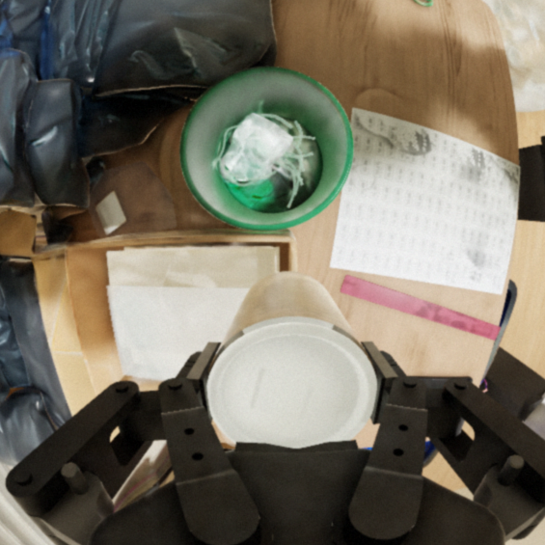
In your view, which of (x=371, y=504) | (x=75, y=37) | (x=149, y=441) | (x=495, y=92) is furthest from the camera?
(x=495, y=92)

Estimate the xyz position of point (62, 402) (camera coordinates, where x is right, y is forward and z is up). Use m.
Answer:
(-0.291, 0.279, -0.177)

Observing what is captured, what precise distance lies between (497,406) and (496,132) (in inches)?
17.47

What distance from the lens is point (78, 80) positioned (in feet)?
0.676

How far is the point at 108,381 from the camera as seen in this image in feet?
0.986

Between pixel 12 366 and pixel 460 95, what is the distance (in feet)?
2.475

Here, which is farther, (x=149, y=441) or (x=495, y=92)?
(x=495, y=92)

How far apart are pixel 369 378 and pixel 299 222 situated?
167 mm

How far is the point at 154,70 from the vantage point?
22.2 centimetres

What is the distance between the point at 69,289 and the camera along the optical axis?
24.5cm

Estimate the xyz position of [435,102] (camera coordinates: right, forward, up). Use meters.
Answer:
(0.227, 0.296, 0.240)

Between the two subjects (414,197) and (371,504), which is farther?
(414,197)

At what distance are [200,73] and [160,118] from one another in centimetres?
9.6

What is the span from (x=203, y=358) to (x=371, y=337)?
312 mm

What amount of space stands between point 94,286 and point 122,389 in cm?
26.6

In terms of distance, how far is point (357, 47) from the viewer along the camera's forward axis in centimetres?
28.7

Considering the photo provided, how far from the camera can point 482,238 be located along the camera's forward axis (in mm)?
328

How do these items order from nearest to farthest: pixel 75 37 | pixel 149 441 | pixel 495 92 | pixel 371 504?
pixel 371 504 < pixel 149 441 < pixel 75 37 < pixel 495 92

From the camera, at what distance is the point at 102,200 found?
1.127ft

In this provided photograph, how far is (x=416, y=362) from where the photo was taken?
37.2 centimetres

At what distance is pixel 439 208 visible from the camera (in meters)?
0.325

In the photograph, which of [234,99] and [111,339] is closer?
[234,99]

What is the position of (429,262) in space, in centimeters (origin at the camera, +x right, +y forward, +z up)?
(21.4, 34.0, 1.3)
